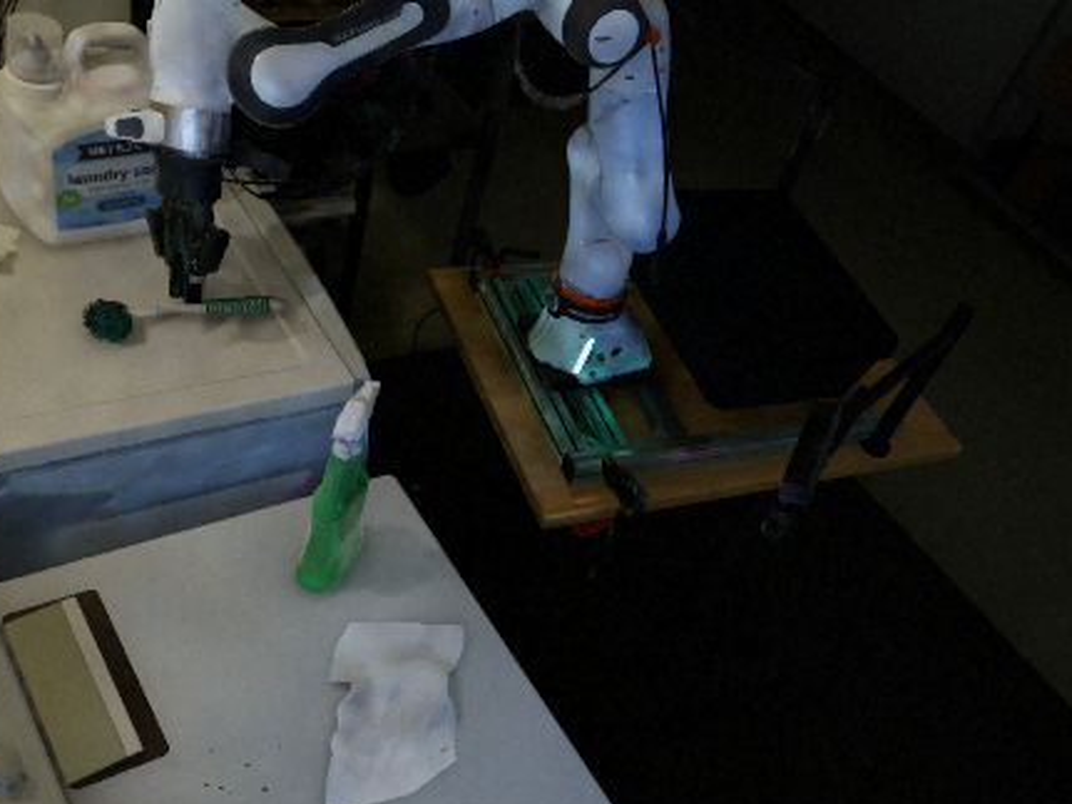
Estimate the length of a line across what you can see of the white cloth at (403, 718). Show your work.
Real span ≈ 12.9 cm
Opposite edges: (338, 717), (454, 720)
Apparent span = √((454 − 338)² + (720 − 717)²) = 116 px
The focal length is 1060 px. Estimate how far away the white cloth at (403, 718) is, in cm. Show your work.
Distance from the camera = focal length × real span ÷ apparent span = 1060 × 12.9 ÷ 116 = 117.9 cm
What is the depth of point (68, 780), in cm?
103.7
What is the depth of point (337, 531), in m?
1.208
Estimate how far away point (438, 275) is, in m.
1.982
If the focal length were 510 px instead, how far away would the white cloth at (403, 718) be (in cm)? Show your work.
Distance from the camera = focal length × real span ÷ apparent span = 510 × 12.9 ÷ 116 = 56.7 cm
